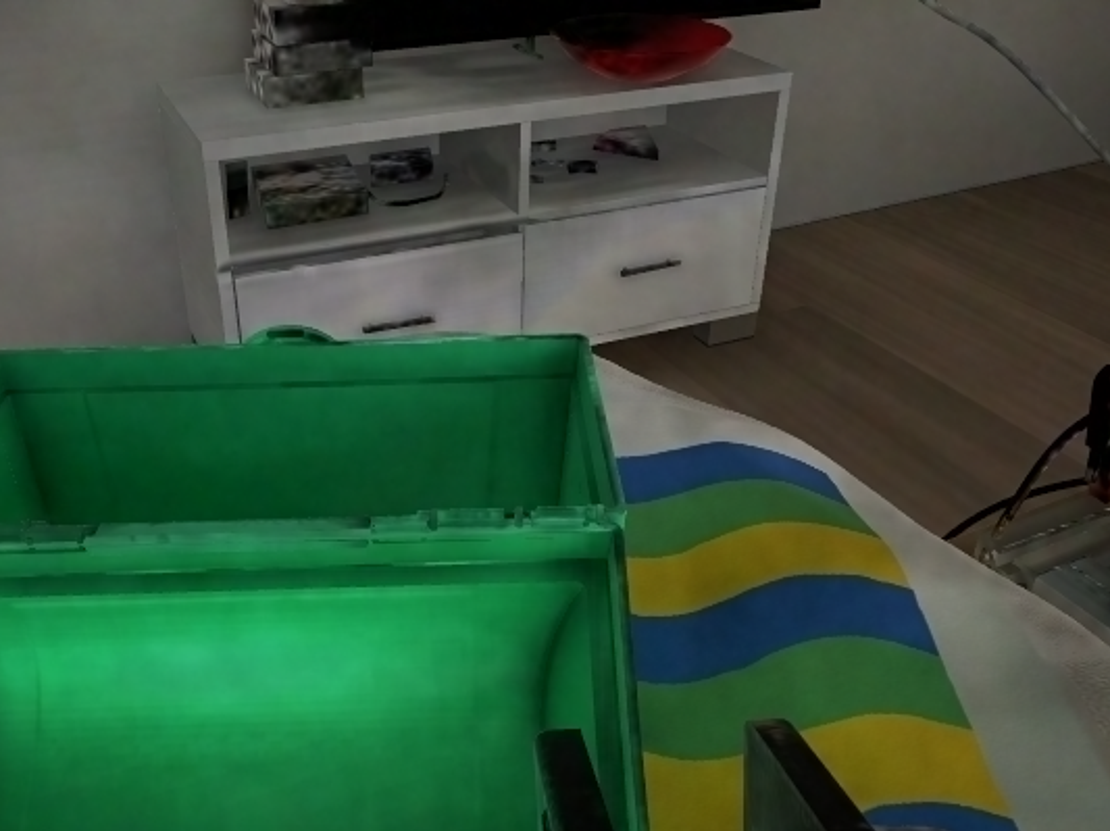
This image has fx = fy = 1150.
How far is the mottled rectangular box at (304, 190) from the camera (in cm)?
215.9
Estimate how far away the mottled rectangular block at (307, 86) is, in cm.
208.6
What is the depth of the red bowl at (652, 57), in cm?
205.5
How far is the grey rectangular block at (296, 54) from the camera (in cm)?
203.7
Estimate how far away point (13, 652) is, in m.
0.218
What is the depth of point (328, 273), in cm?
200.6
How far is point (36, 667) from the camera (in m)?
0.219
